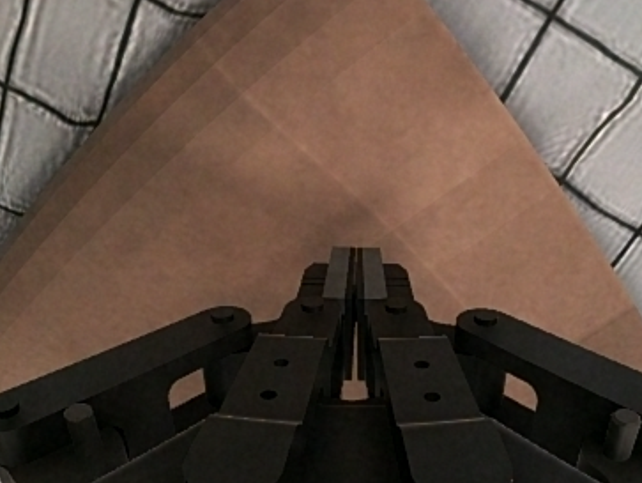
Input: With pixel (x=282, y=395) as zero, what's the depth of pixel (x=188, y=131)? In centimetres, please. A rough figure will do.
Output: By about 7cm.
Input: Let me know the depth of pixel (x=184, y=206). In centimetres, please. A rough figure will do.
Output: Somewhere near 16cm.
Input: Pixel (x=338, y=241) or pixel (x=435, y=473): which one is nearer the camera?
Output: Pixel (x=435, y=473) is the nearer one.
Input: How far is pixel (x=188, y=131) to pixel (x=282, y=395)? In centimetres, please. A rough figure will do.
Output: Estimated: 9cm.
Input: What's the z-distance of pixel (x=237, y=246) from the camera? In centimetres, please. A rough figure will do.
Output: It's roughly 18cm from the lens.
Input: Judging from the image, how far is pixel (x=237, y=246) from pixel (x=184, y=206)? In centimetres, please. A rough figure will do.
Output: The distance is about 2cm.
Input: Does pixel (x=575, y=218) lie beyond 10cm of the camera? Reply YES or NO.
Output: YES.
